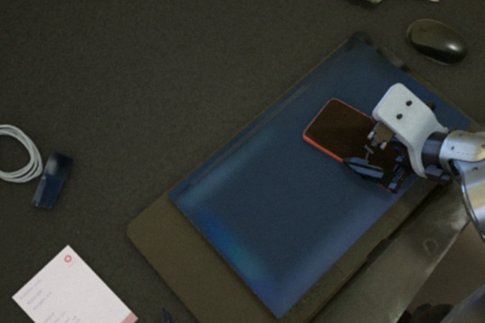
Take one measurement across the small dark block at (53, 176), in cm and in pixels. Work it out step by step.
Real span ≈ 7.4 cm
Endpoints: (41, 206), (62, 155)
Span in pixels = sqrt((62 - 41)^2 + (206 - 155)^2) = 55 px
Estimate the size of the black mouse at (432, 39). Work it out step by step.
Real span ≈ 9.9 cm
Endpoints: (408, 27), (466, 56)
Span in pixels = sqrt((466 - 408)^2 + (56 - 27)^2) = 65 px
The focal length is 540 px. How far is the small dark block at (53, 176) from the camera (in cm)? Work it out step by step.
Depth = focal length * real span / span in pixels = 540 * 7.4 / 55 = 72.7 cm
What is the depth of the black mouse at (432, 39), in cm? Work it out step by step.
Depth = focal length * real span / span in pixels = 540 * 9.9 / 65 = 82.2 cm
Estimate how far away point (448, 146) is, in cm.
57.8
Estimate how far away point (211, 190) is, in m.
0.707
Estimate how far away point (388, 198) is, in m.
0.682
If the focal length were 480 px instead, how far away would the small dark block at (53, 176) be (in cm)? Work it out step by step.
Depth = focal length * real span / span in pixels = 480 * 7.4 / 55 = 64.6 cm
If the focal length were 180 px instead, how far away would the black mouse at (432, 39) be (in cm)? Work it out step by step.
Depth = focal length * real span / span in pixels = 180 * 9.9 / 65 = 27.4 cm
